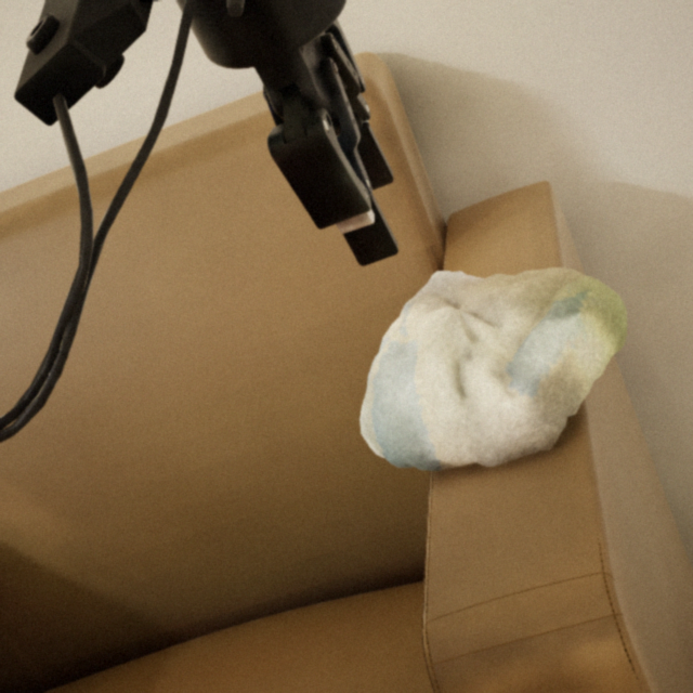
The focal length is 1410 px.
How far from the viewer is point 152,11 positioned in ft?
4.327

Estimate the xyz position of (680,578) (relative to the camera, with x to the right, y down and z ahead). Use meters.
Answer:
(0.273, 0.190, 1.157)

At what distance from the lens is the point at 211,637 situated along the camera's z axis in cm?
127.2

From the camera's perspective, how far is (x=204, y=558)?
1.272 meters

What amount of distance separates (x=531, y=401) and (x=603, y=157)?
59.2 centimetres

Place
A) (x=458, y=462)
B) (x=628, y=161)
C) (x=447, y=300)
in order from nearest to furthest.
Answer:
(x=458, y=462)
(x=447, y=300)
(x=628, y=161)

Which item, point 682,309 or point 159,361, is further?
point 682,309

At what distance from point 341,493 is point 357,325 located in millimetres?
150

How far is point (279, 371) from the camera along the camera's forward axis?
122.6cm

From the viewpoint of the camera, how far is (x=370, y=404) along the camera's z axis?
865 millimetres

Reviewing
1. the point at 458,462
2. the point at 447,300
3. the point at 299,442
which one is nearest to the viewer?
the point at 458,462

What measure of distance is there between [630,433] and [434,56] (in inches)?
15.90

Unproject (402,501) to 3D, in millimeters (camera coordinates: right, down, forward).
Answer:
(49, 136, 1235)

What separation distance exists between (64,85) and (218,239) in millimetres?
625

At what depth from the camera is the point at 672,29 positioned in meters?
1.286

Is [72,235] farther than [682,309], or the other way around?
[682,309]

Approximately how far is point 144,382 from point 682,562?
0.509 metres

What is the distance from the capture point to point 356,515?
4.079ft

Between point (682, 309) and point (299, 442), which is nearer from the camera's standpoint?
point (299, 442)

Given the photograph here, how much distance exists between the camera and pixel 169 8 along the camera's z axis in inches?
51.83

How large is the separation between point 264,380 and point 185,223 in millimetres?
153

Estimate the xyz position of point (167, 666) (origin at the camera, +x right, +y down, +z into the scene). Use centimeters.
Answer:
(-15.8, 28.2, 124.8)

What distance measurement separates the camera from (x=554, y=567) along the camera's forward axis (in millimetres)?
707
